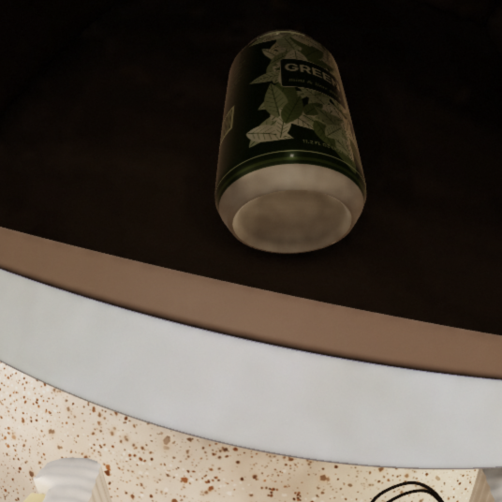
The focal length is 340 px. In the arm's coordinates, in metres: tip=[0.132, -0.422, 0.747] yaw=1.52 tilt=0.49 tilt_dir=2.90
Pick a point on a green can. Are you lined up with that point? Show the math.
Green can: pixel (311, 169)
Where the gripper would land: (257, 423)
Gap right in the image: about 0.006 m
Gap up in the image: about 0.104 m
Image right, in the arm's axes = (cos(yaw), sin(yaw)) = (cos(1.52), sin(1.52)) = (0.051, 0.999)
Image up, in the arm's axes = (-sin(yaw), cos(yaw)) = (-0.999, 0.051)
Move = gap right * image right + gap up * image up = 0.006 * (0.051, 0.999) + 0.104 * (-0.999, 0.051) = (-0.104, 0.011) m
Target = tip + move = (0.132, -0.422) + (-0.104, 0.011) = (0.028, -0.411) m
Distance to move = sqrt((-0.104)^2 + 0.011^2) = 0.105 m
Lined up (within 0.02 m)? 0.105 >= 0.02, so no
